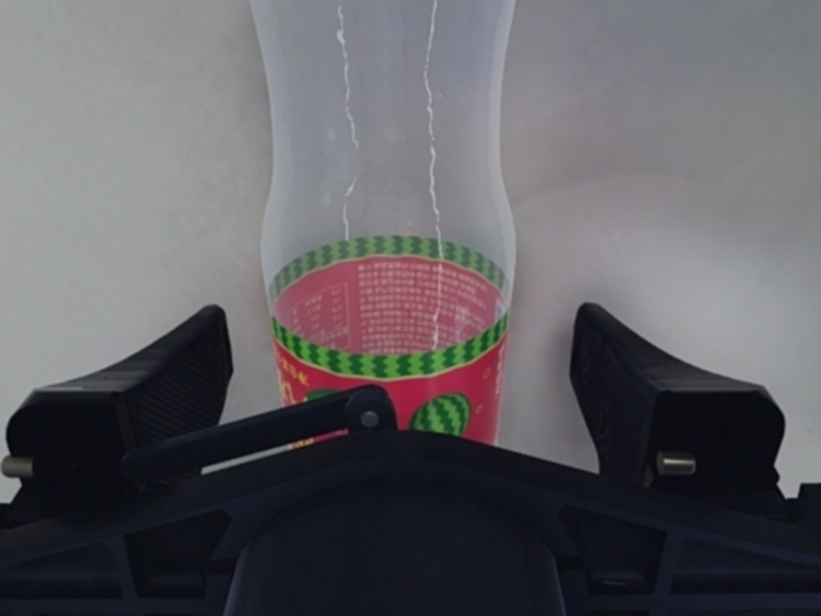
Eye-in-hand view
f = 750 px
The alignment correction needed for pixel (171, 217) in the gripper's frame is 2.8 inches left and 0.9 inches up.
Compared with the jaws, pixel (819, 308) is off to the right.
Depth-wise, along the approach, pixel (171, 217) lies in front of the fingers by 1.3 inches.
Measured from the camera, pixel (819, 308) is 8.4 inches away.
